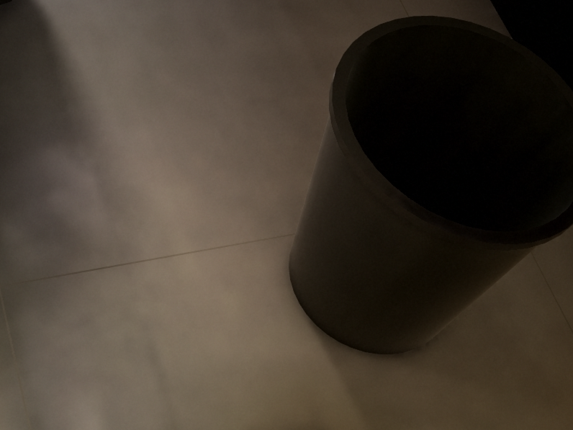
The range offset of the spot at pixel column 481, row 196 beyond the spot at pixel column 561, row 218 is 214 mm.
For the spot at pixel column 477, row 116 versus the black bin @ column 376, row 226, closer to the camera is the black bin @ column 376, row 226.
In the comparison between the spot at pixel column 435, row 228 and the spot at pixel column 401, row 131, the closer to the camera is the spot at pixel column 435, row 228.
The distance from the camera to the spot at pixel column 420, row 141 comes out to 1055 mm.
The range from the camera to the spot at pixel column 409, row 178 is 1099 mm.
